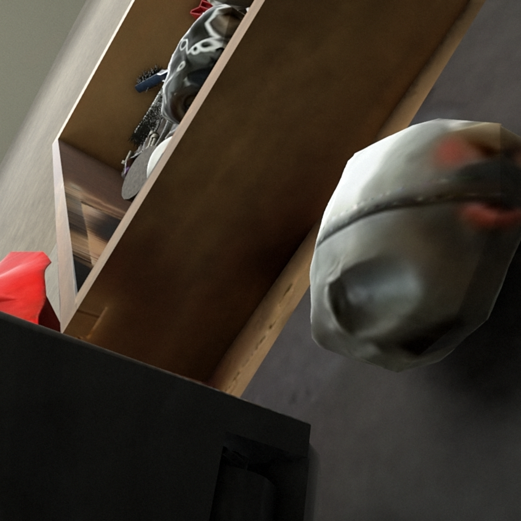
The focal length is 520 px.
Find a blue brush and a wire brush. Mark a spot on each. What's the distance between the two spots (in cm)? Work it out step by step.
Blue brush: at (146, 85), depth: about 60.9 cm
Wire brush: at (151, 113), depth: about 60.7 cm
Offset across the image: about 3.5 cm
Depth offset = 60.9 - 60.7 = 0.2 cm
Distance = sqrt(offset across the image^2 + depth offset^2) = sqrt(3.5^2 + 0.2^2) = 3.5 cm
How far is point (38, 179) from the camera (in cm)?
135.2
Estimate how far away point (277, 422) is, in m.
0.117
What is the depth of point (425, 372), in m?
0.194
